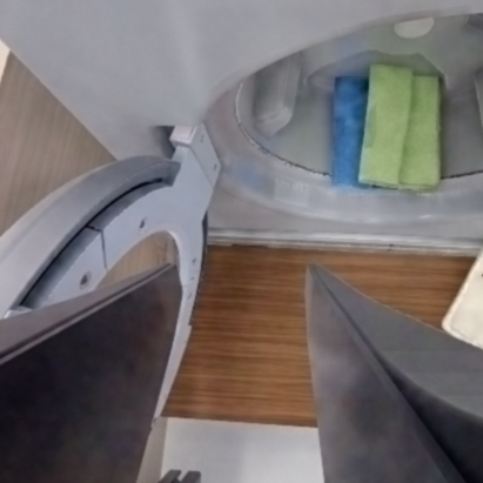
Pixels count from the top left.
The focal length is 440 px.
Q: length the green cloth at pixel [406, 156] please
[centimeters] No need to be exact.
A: 10
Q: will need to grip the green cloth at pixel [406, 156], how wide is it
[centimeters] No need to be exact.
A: 6
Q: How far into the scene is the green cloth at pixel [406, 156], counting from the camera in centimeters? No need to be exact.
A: 36
